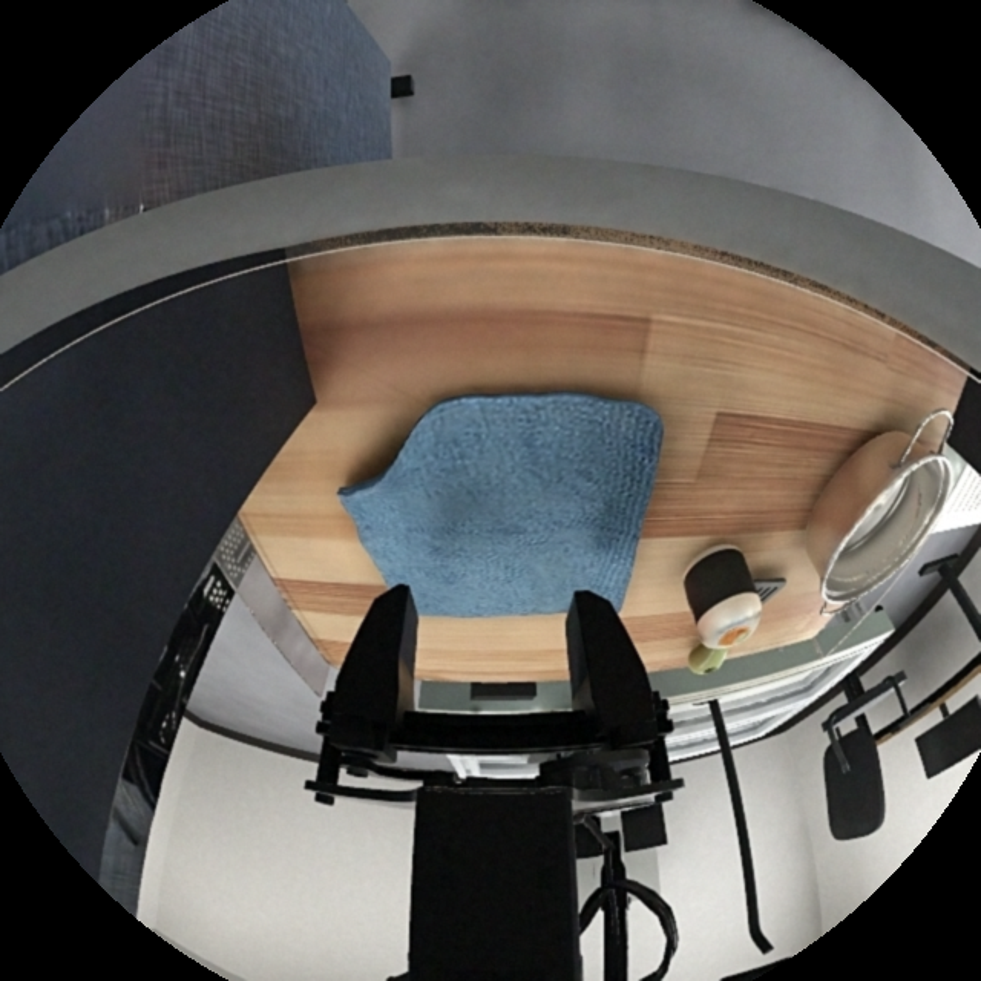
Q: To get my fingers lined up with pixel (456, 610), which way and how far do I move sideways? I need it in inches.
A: left 0.7
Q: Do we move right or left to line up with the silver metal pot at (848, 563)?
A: right
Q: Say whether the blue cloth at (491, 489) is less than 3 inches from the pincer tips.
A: Yep.
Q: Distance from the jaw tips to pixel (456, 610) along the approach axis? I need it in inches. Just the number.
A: 1.1
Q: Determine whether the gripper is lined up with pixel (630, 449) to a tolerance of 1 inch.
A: Nope.
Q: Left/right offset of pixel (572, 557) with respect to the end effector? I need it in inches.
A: right 1.2
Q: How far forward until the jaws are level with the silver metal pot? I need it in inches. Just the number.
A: 0.7
